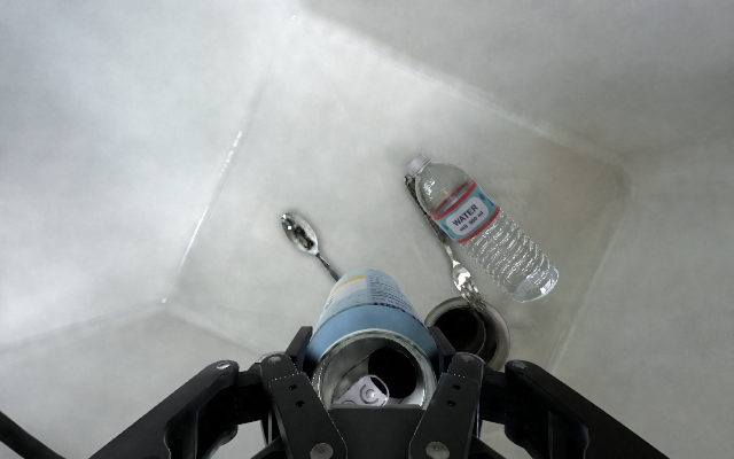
<question>Distance of the metal utensil at 298,238 from the lens?</question>
<answer>0.323 m</answer>
<question>For this image, determine the depth of the fork at 459,275.</question>
<answer>0.331 m</answer>
<question>What's the distance to the plastic bottle at 483,215 from the camera position?</question>
<answer>0.270 m</answer>
<question>Say how far the fork at 459,275 is from the metal utensil at 298,238.</question>
<answer>0.203 m</answer>
<question>Distance of the surface at 541,398 from camera < 0.046 m?</question>
<answer>nope</answer>
<question>The surface at 699,255 from the plastic bottle at 483,215, distance?</question>
<answer>0.188 m</answer>
<question>How big is the depth gap between the surface at 100,354 and the surface at 69,146?</question>
<answer>0.051 m</answer>
<question>distance camera the surface at 440,215</question>
<answer>0.282 m</answer>
